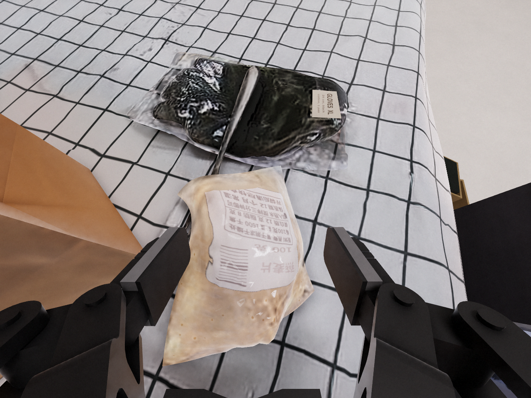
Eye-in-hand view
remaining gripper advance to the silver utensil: 12.4 centimetres
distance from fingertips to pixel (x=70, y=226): 12.1 centimetres
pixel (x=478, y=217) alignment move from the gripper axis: right by 28.4 centimetres, down by 6.0 centimetres
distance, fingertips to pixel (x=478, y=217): 32.0 centimetres
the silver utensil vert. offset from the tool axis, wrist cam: up by 8.0 centimetres
